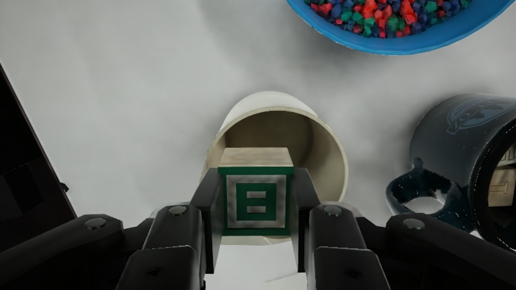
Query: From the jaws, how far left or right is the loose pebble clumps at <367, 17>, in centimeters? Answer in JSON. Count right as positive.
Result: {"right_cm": 7.1}
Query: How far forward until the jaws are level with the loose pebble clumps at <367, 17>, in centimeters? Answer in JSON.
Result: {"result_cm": 9.9}
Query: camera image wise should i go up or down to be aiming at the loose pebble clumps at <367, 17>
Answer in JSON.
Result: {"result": "up"}
